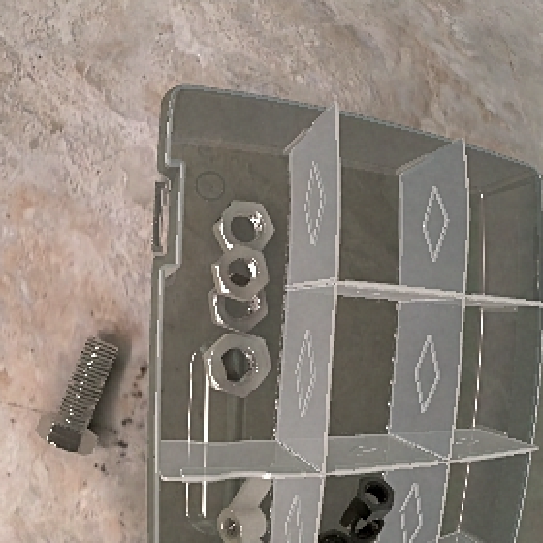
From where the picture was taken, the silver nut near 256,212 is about 8.6 inches away.
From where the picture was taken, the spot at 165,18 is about 9.1 inches away.
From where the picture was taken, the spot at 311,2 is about 10.2 inches away.
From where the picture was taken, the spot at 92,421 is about 8.0 inches away.
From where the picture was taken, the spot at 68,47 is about 8.4 inches away.
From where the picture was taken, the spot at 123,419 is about 8.1 inches away.
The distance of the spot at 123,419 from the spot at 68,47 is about 7.4 inches.
